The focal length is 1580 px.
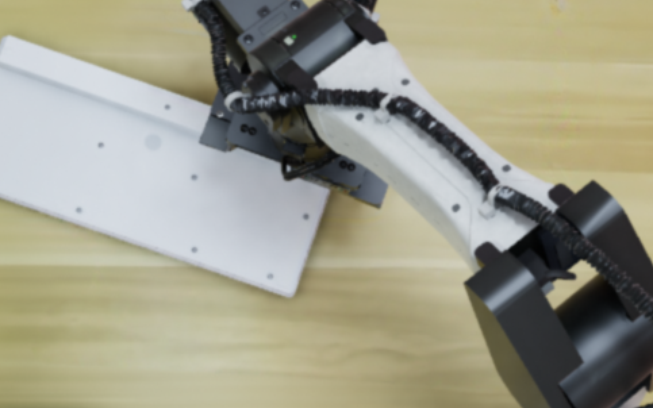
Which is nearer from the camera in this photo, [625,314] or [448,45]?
[625,314]

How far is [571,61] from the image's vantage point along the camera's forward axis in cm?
129.9

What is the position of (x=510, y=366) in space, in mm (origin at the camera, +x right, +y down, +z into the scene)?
(100, 89, 855)

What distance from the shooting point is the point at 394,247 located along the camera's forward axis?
4.134ft

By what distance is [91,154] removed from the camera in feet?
4.087

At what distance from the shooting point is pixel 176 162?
1.249 meters

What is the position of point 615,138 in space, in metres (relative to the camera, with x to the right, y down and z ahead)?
(0.238, -0.054, 1.289)

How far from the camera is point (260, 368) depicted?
1235 millimetres

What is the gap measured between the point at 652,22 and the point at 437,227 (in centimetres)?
49.4

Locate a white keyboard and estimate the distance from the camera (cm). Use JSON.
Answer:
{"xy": [7, 149], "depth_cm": 124.2}

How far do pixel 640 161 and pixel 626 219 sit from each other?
47.5cm

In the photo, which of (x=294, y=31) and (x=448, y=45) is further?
(x=448, y=45)

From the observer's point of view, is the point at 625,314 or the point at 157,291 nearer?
the point at 625,314

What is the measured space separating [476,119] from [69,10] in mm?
340

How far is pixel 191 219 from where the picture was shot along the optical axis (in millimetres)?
1242

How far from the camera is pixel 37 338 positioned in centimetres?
122.8

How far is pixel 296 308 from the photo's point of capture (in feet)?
4.087

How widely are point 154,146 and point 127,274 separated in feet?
0.338
